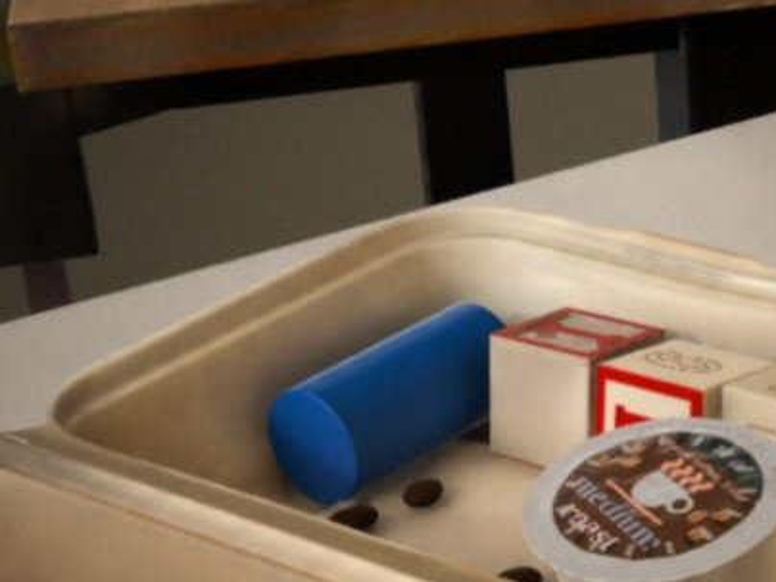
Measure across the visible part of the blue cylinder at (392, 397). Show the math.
Real span ≈ 2.9 cm
Edge pixels: (367, 347), (423, 457)
Apparent span = √((423 − 367)² + (457 − 347)²) = 123 px
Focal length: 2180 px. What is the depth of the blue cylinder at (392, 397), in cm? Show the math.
Distance = focal length × real span ÷ apparent span = 2180 × 2.9 ÷ 123 = 51.4 cm
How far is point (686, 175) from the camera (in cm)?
71.8
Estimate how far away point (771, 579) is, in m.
0.40
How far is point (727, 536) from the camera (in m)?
0.39
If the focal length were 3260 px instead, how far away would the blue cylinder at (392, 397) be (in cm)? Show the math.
Distance = focal length × real span ÷ apparent span = 3260 × 2.9 ÷ 123 = 76.9 cm
